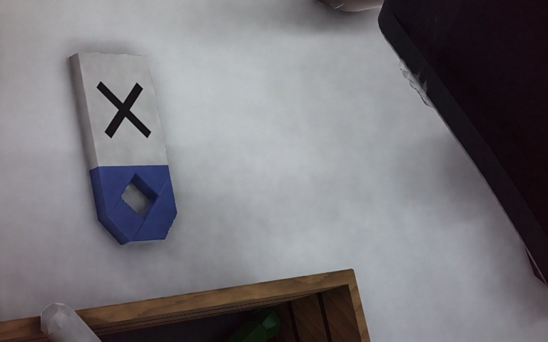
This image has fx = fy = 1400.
<question>Could you estimate how far the tag at pixel (127, 126) is from the camera? [centimetres] Return JSON.</question>
<answer>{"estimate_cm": 37.6}</answer>
<question>Could you estimate how far the spot at (539, 294) is from the camera? [centimetres] Return JSON.</question>
<answer>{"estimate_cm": 49.1}</answer>
<question>Could you estimate how far the spot at (302, 189) is from the camera? [centimetres] Return JSON.</question>
<answer>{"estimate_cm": 42.3}</answer>
<question>Could you estimate how far the spot at (407, 265) is from the camera? [centimetres] Return JSON.</question>
<answer>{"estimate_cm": 44.7}</answer>
<question>Could you estimate how far the spot at (31, 325) is from the camera? [centimetres] Return JSON.</question>
<answer>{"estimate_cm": 30.1}</answer>
<question>Could you estimate how far the spot at (472, 318) is from the camera? [centimetres] Return JSON.</question>
<answer>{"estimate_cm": 46.2}</answer>
<question>What's the z-distance of the spot at (429, 263) from the camera? [centimetres] Return JSON.</question>
<answer>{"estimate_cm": 45.5}</answer>
